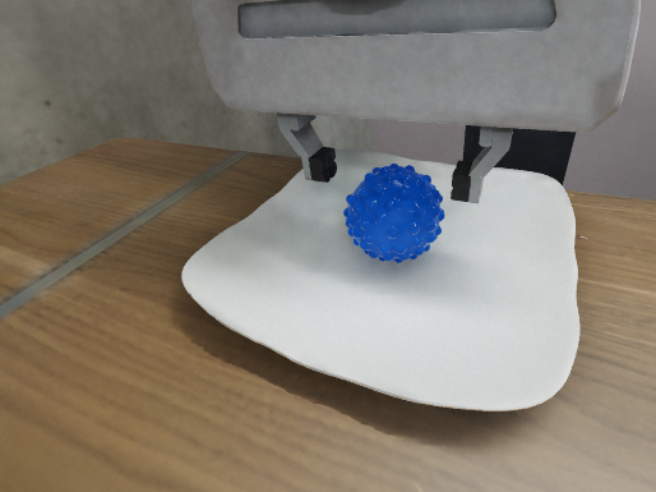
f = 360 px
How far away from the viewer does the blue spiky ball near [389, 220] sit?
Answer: 0.200 m
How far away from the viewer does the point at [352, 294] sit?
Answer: 0.213 m
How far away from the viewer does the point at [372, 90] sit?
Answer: 0.164 m
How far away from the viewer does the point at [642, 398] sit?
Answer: 0.152 m
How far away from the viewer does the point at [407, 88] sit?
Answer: 0.156 m
